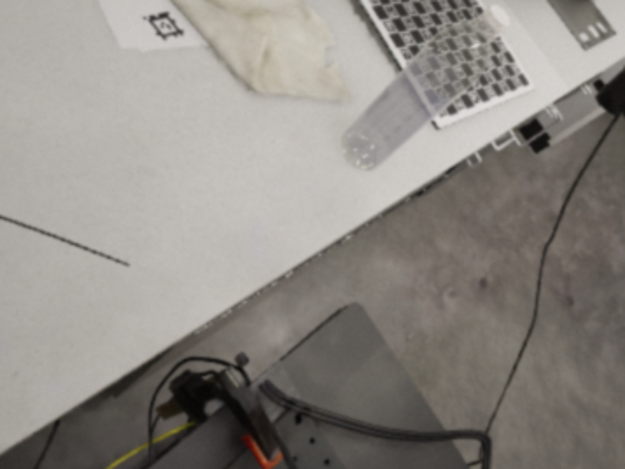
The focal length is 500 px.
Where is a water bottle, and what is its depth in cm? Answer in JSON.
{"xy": [459, 58], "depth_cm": 55.7}
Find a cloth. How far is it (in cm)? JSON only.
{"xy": [279, 48], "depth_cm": 72.8}
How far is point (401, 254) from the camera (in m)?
1.879
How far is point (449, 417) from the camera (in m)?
1.676
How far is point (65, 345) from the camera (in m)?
0.444
